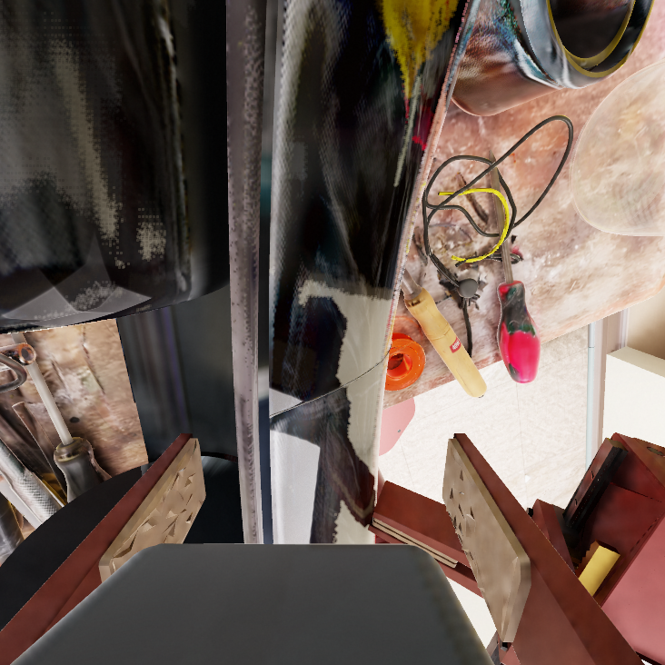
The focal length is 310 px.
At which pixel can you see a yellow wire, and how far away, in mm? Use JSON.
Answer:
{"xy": [491, 252], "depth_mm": 265}

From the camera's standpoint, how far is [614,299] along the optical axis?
327 mm

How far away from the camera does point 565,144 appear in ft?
0.849

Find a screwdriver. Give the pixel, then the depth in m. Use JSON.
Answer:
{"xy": [520, 349], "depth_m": 0.283}

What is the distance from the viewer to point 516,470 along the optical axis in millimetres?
1649

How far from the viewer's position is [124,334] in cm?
17.8

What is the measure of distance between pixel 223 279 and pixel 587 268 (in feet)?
1.180

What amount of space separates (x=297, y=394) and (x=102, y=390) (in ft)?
0.770

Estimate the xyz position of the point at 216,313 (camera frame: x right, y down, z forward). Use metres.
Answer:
(-0.066, -0.011, 0.181)

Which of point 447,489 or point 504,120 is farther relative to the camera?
point 504,120

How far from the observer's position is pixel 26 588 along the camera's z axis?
142 millimetres

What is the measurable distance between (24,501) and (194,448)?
0.251m

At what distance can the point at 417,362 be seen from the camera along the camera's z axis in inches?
11.02

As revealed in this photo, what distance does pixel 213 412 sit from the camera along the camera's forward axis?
0.209m

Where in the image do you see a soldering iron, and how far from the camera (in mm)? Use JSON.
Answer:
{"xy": [421, 304], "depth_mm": 256}

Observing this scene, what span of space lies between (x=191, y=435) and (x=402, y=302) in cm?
21.8

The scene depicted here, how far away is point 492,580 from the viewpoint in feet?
0.218

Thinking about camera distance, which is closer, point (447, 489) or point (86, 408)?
point (447, 489)

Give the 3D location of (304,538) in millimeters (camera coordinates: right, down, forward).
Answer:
(-10, 75, 115)

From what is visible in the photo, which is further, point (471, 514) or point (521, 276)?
point (521, 276)
